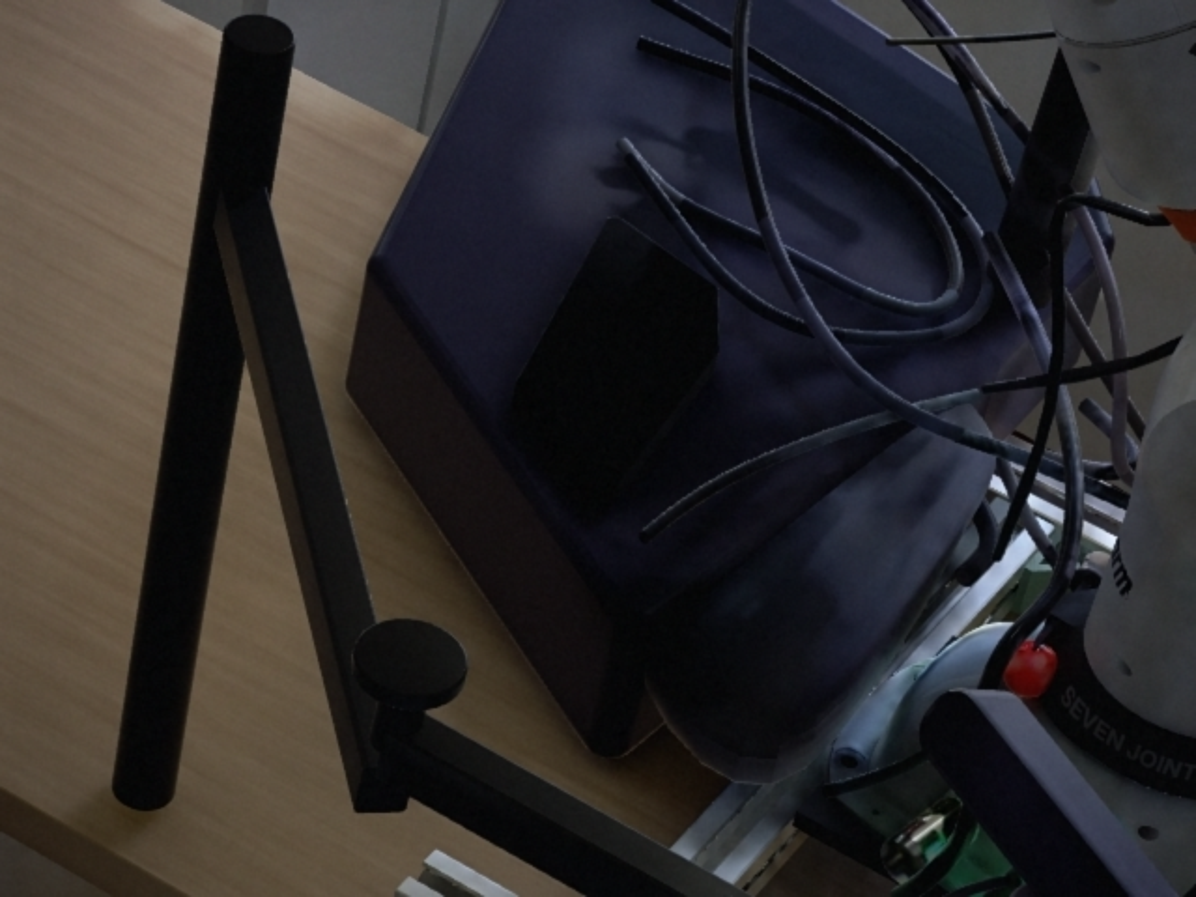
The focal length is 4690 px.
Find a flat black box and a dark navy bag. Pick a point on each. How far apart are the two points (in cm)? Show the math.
Flat black box: pixel (625, 380), depth ≈ 243.6 cm
Dark navy bag: pixel (840, 619), depth ≈ 236.4 cm
Gap across the image ≈ 16.3 cm
Depth gap = 243.6 - 236.4 = 7.2 cm
Distance = √(gap across the image² + depth gap²) = √(16.3² + 7.2²) = 17.8 cm
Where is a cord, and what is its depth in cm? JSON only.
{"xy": [933, 311], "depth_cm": 254.6}
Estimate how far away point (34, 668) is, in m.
2.38
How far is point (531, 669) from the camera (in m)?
2.44
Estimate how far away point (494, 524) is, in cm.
243.7
